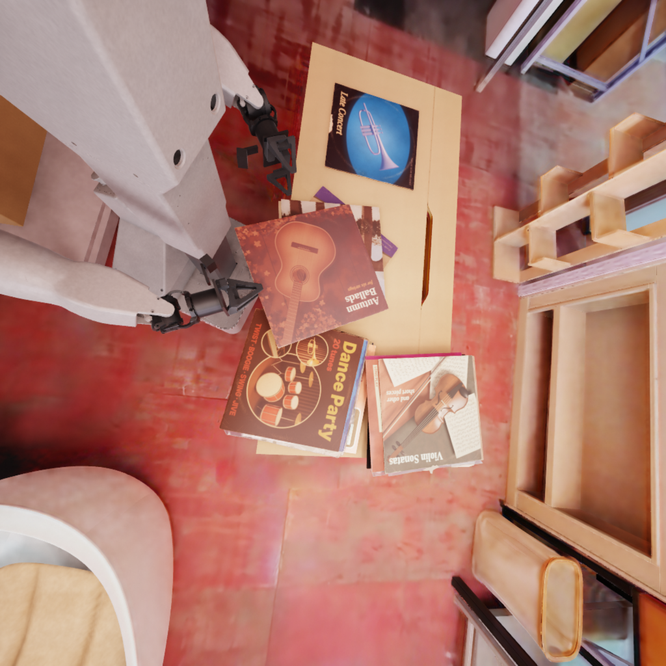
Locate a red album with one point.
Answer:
(377, 430)

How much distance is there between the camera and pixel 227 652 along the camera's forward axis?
128.2 cm

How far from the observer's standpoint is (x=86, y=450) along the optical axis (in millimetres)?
1247

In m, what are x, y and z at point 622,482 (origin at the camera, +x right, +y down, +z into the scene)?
(1.454, 0.754, 1.329)

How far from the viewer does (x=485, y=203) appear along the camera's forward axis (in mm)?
1922

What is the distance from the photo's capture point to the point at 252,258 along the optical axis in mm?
644

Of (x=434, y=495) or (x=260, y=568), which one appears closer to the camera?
(x=260, y=568)

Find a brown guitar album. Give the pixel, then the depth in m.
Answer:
[333,268], 0.696 m

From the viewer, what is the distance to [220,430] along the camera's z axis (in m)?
1.380

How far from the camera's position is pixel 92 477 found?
92.5 centimetres

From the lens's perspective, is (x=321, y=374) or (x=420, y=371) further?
(x=420, y=371)

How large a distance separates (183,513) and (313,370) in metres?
1.200

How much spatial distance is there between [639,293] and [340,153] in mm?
1579

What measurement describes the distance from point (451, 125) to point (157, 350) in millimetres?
1633

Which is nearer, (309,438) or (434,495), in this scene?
(309,438)

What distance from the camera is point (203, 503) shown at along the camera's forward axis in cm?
132.7

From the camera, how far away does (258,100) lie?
64.6 centimetres

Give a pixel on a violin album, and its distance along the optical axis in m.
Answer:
[426,421], 0.761 m

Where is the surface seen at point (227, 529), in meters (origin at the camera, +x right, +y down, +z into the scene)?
(-0.535, 0.994, 1.338)

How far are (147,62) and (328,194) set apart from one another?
0.586 metres
